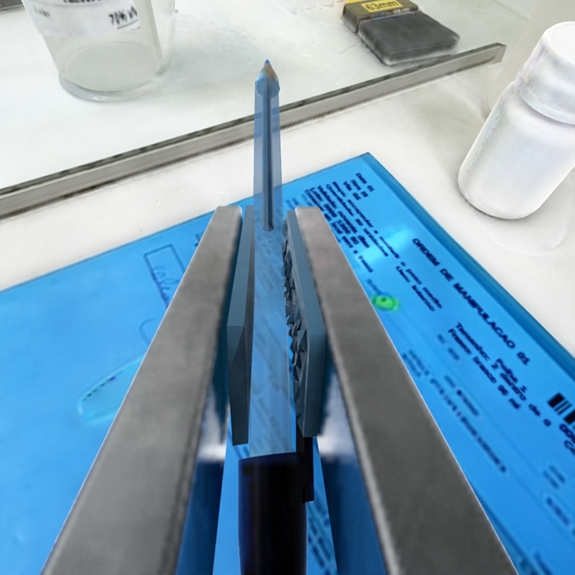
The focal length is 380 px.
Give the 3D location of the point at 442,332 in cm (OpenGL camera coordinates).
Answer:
(6.8, -2.0, -16.7)

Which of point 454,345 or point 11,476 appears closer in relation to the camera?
point 11,476

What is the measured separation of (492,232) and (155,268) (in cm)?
18.3

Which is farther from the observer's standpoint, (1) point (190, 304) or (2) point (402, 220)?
(2) point (402, 220)

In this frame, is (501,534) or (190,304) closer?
(190,304)

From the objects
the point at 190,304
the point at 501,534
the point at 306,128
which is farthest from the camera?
the point at 306,128

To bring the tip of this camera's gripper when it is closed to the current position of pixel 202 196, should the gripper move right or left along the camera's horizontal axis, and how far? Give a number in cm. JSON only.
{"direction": "left", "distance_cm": 4.4}

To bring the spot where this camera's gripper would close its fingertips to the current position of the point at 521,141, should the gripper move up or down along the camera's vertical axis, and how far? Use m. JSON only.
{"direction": "up", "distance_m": 0.059}

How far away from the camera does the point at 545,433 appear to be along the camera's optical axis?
0.146 m

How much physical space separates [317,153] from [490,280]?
128 millimetres

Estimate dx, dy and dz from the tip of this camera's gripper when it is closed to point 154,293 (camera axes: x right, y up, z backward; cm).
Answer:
(-5.4, -1.4, -7.3)

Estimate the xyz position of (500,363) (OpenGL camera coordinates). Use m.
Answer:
(0.090, -0.032, -0.161)

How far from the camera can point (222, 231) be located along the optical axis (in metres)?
0.075

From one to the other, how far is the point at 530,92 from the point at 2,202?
0.261m

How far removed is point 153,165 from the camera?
223mm

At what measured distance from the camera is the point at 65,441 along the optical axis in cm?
13.7

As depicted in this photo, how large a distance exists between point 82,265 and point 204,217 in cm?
6.0

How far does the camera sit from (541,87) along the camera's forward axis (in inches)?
6.60

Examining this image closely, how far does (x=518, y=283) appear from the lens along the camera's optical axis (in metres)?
0.198

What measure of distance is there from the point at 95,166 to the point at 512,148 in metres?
0.217

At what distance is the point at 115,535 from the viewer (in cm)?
2.4

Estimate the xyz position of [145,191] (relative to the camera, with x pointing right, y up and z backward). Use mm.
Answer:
(-81, 55, -218)

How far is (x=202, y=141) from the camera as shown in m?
0.228

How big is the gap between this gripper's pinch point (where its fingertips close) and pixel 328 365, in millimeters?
56

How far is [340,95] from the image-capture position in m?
0.256

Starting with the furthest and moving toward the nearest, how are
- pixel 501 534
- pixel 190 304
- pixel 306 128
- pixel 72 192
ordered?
1. pixel 306 128
2. pixel 72 192
3. pixel 501 534
4. pixel 190 304

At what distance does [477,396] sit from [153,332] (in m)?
0.135
